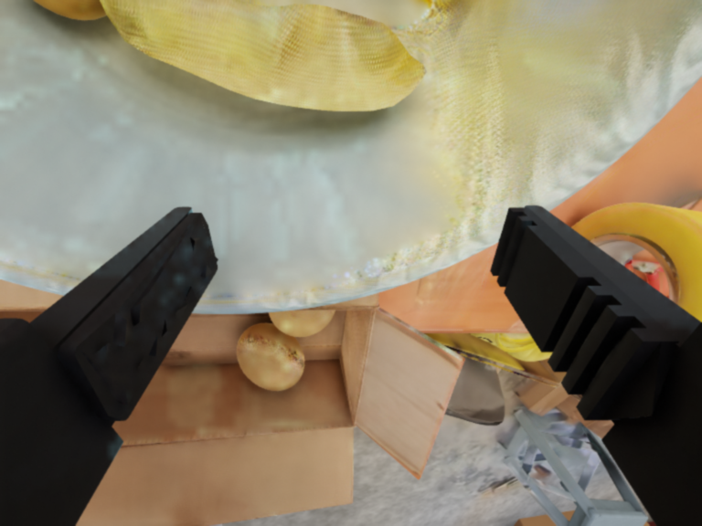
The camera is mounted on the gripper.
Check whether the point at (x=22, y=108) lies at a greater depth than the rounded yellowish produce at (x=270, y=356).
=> No
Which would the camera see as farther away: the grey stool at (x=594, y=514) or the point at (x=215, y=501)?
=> The grey stool at (x=594, y=514)
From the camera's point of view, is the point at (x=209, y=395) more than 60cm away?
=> No
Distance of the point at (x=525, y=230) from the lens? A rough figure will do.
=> 6cm
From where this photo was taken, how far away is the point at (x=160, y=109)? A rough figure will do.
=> 17cm
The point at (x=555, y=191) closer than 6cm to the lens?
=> No
